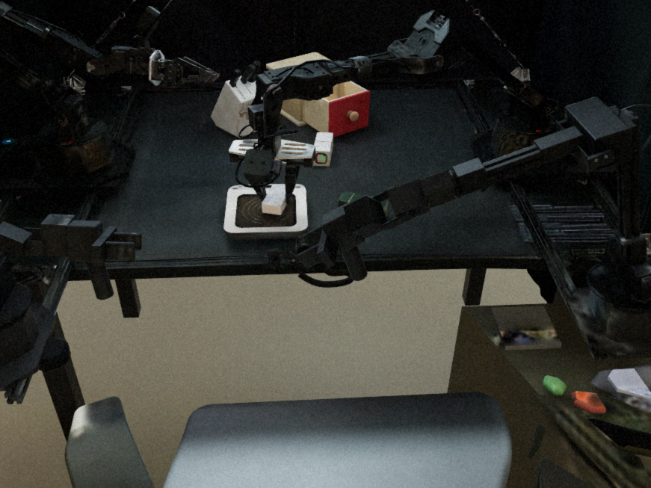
As seen in the photo, which lies farther from the camera: the flat black pointed sheet near (x=631, y=444) or the point at (x=393, y=118)? the point at (x=393, y=118)
How far do you reckon the point at (x=7, y=158) is from the streaky brown-green slab near (x=588, y=439)? Roughly is fine. 1.2 m
Hey, which is nearer the camera, the flat dark box near (x=528, y=319) or the streaky brown-green slab near (x=588, y=439)? the streaky brown-green slab
How far off is the white speckled block near (x=274, y=204) from whoever took this picture? Roughly is fine. 1.2 m
